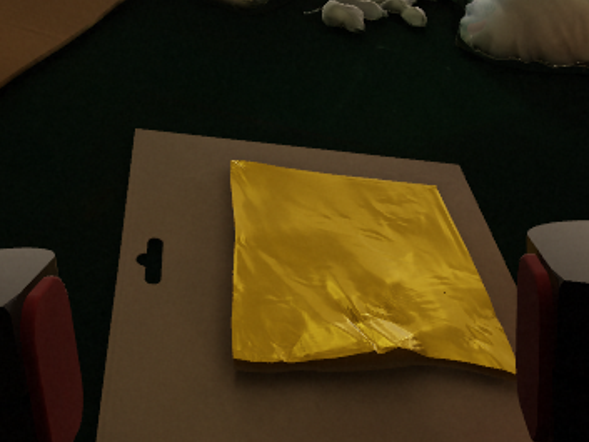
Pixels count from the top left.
pixel (182, 384) range from camera	25.0 centimetres
more distant of pixel (176, 57) / pixel (231, 297)	pixel (176, 57)
less depth (pixel (496, 84) vs the flat yellow square at (362, 284))	the flat yellow square at (362, 284)
pixel (226, 129) z distance from camera	39.3 centimetres
pixel (588, 175) camera distance	42.4 centimetres
